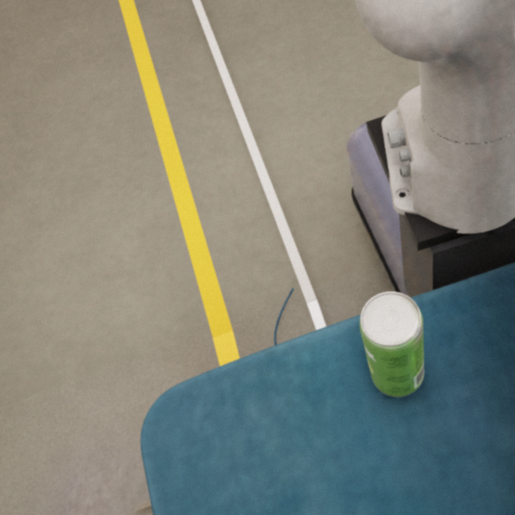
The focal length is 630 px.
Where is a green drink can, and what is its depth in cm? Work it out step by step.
Position in the image: (402, 339)
Edges: (363, 345), (423, 343)
Apparent size = √((423 - 363)² + (345 - 343)²) = 60 px
True size ≈ 5.4 cm
Distance from the camera = focal length × true size / apparent size = 630 × 5.4 / 60 = 56.7 cm
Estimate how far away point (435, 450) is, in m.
0.64
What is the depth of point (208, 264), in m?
1.70
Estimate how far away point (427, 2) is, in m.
0.42
